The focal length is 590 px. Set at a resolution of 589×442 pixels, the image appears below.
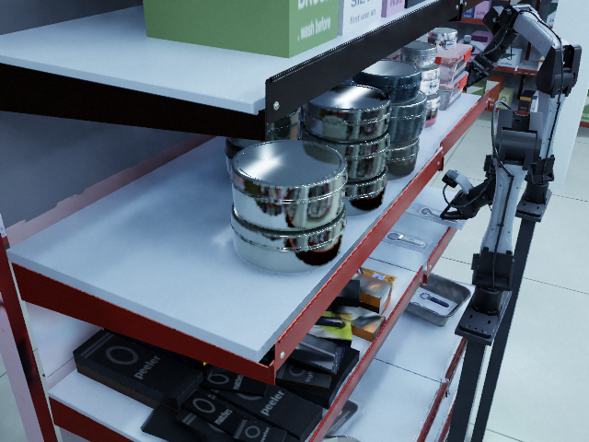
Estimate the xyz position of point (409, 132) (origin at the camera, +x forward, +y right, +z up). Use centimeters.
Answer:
(117.6, 22.9, 17.8)

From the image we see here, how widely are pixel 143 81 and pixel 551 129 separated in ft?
4.543

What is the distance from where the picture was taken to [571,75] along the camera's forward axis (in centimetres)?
163.4

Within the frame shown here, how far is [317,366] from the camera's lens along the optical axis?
44.02 inches

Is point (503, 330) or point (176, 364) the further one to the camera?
point (503, 330)

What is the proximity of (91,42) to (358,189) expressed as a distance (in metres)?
0.491

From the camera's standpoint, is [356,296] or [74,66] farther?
[356,296]

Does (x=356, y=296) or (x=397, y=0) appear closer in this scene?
(x=397, y=0)

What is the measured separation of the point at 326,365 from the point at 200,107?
2.119 ft

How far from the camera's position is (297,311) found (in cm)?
85.0

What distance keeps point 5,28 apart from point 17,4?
4.2 centimetres

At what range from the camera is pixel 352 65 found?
0.775 meters

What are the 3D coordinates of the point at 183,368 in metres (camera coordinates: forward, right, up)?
(1.109, -0.209, -0.279)

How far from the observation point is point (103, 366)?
111.4cm

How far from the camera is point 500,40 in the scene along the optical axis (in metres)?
1.758

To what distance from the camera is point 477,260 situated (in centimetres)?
130.4

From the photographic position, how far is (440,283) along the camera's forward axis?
196.0 centimetres
